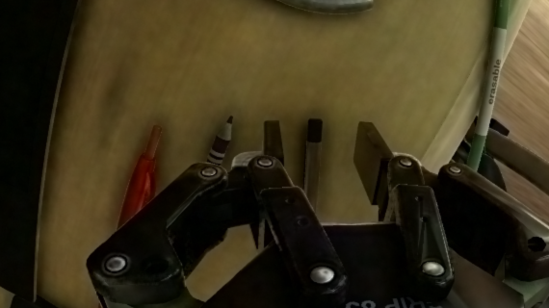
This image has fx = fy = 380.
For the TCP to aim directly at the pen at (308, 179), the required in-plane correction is 1 millimetre left and 29 millimetres down.
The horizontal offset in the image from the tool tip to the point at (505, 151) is 278 millimetres right.
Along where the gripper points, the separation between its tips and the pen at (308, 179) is 10 millimetres.
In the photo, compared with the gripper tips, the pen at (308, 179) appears lower.
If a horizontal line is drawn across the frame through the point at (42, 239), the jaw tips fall above it.
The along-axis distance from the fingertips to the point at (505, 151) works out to 199 millimetres.
